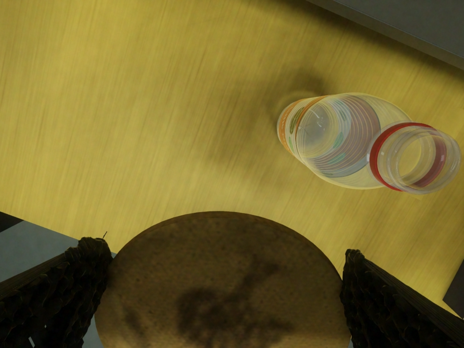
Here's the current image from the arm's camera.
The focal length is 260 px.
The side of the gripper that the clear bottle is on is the right.
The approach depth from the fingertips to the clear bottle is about six centimetres.
